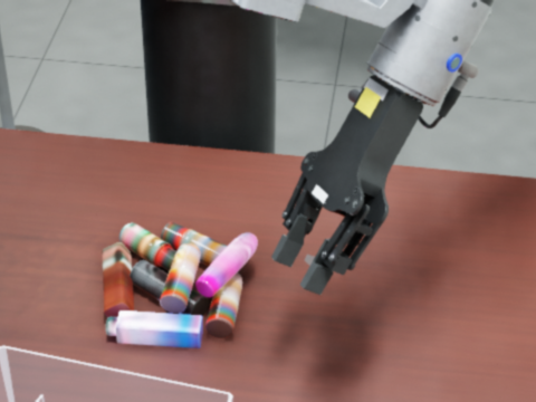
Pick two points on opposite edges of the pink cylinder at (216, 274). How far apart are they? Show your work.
Physical span ≈ 3.2 cm
Edge pixels: (199, 292), (227, 264)
Apparent span = √((227 - 199)² + (292 - 264)²) = 40 px
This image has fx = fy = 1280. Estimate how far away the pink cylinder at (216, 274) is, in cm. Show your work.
Distance from the camera = focal length · physical span / apparent span = 1280 · 3.2 / 40 = 102.4 cm
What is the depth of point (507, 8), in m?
2.784
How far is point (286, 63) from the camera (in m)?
2.617
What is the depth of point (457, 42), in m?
0.857
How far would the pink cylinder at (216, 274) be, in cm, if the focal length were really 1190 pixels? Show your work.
Distance from the camera = focal length · physical span / apparent span = 1190 · 3.2 / 40 = 95.2 cm
